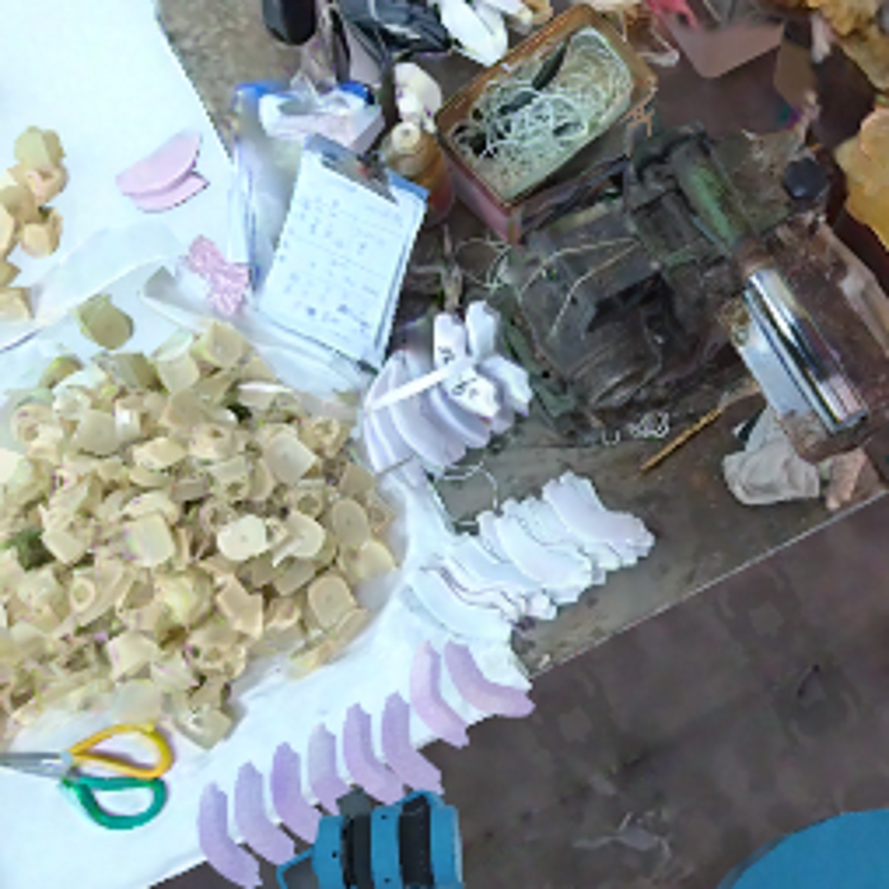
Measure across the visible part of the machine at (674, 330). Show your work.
Real size ≈ 34.8 cm
Endpoints: (532, 398), (825, 259)
Apparent size = √((825 − 532)² + (398 − 259)²) = 324 px
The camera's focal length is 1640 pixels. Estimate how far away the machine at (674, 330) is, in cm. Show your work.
Depth = focal length × real size / apparent size = 1640 × 34.8 / 324 = 176.1 cm
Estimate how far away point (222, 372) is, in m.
1.811
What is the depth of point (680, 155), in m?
1.644
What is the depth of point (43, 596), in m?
1.657
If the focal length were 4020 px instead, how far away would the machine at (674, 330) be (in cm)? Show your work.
Depth = focal length × real size / apparent size = 4020 × 34.8 / 324 = 431.8 cm
